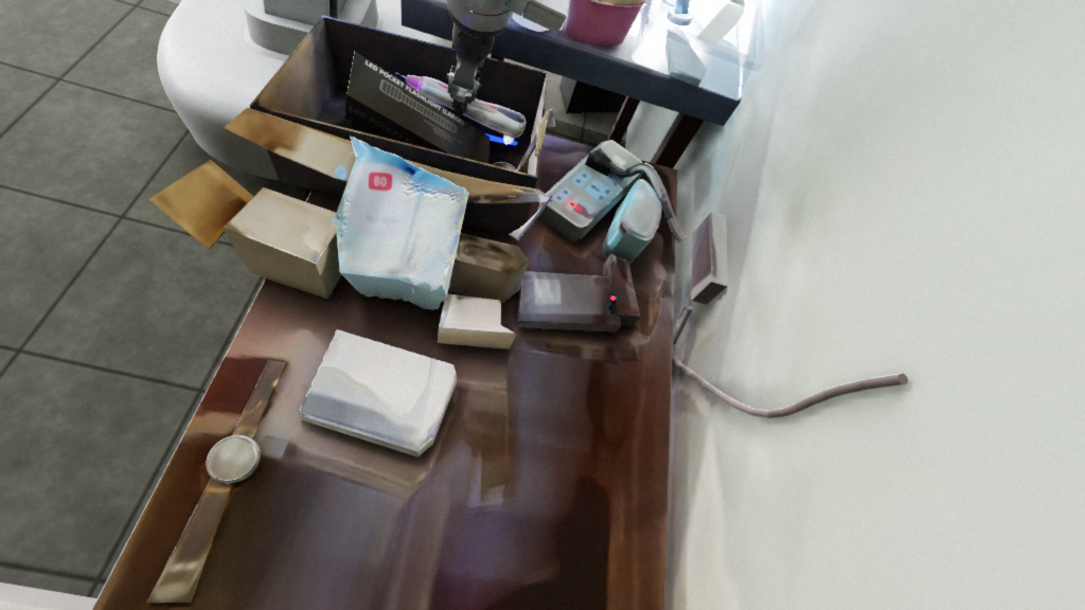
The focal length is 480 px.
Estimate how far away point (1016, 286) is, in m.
0.282
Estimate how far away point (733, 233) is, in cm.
64.5
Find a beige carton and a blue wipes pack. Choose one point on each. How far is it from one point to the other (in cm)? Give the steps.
Beige carton: at (278, 239), depth ≈ 51.7 cm
Blue wipes pack: at (394, 250), depth ≈ 54.1 cm
Offset across the image ≈ 11.7 cm
Depth offset = 54.1 − 51.7 = 2.4 cm
Total distance = √(offset across the image² + depth offset²) = √(11.7² + 2.4²) = 11.9 cm
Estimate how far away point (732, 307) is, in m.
0.598
